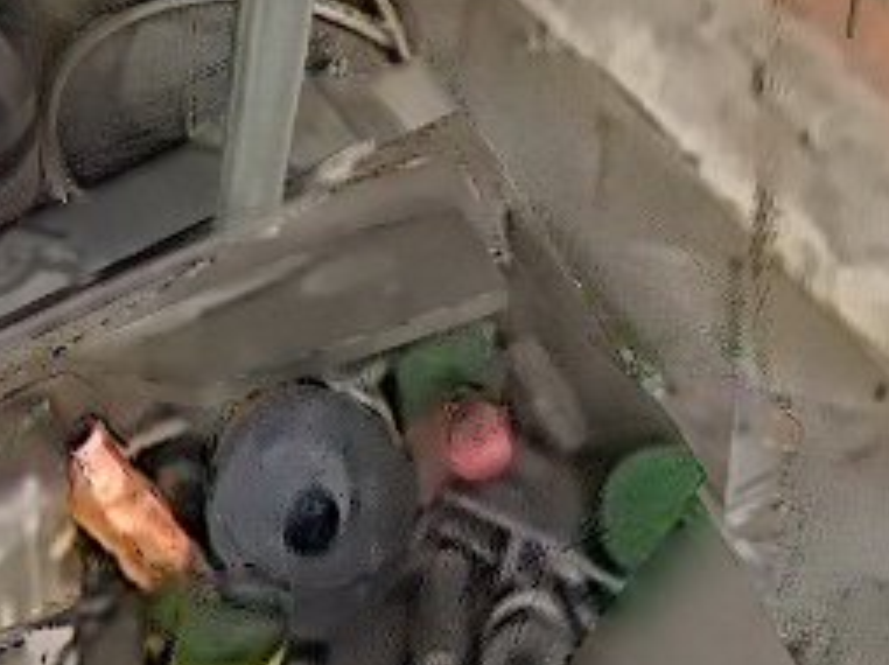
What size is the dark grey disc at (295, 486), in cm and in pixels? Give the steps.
Real size ≈ 6.9 cm
Edges: (214, 486), (416, 486)
Apparent size = 416 - 214 = 202 px
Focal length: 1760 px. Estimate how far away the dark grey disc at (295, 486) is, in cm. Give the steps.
Depth = focal length × real size / apparent size = 1760 × 6.9 / 202 = 60.1 cm
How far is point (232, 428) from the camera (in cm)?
60.5
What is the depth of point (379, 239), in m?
0.674
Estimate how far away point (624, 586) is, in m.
0.620
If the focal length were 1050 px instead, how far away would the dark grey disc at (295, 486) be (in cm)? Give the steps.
Depth = focal length × real size / apparent size = 1050 × 6.9 / 202 = 35.9 cm
